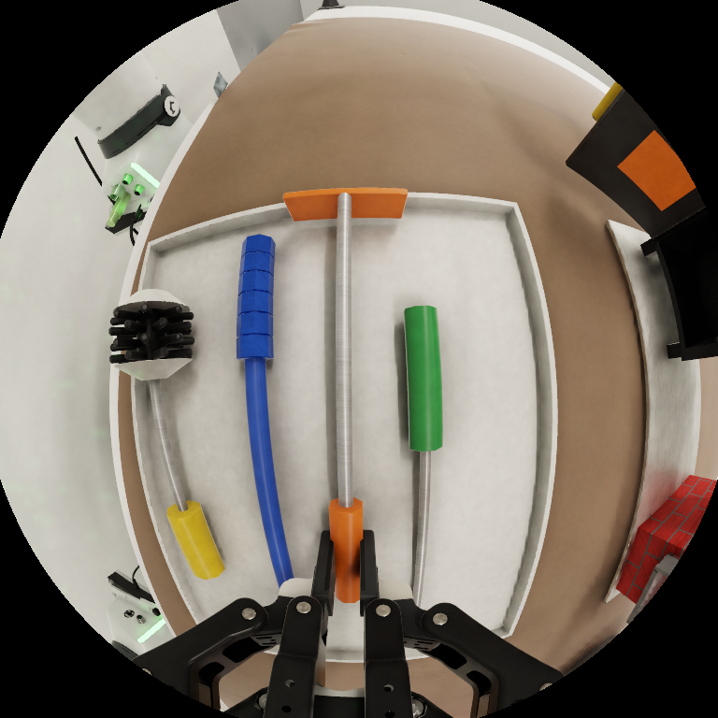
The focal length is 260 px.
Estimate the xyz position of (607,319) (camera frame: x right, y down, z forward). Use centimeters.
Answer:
(17.1, -2.7, 12.0)

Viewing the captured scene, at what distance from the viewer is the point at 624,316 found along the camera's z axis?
0.120 m

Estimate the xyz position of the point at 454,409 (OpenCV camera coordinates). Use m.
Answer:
(0.045, 0.024, 0.114)

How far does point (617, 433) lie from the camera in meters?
0.112

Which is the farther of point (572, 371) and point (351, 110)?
point (351, 110)

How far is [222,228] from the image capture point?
12.5 cm

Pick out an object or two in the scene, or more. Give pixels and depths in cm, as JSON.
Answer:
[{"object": "rake", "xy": [341, 512], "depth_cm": 9.0}, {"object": "hook", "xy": [430, 439], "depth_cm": 10.0}, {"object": "brush", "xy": [188, 524], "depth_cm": 9.2}, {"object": "long blue rod", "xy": [249, 320], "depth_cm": 10.5}]

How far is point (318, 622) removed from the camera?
0.170 feet

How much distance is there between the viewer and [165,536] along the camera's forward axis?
4.16 inches

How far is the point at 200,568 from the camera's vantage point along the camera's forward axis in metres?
0.089

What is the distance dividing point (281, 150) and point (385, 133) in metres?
0.075

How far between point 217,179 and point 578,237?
0.265 metres

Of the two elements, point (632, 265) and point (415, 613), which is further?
point (632, 265)

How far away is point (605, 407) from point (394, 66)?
36.5 cm

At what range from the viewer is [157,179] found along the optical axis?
0.222 m

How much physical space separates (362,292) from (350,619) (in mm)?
193

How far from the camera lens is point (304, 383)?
4.64 inches
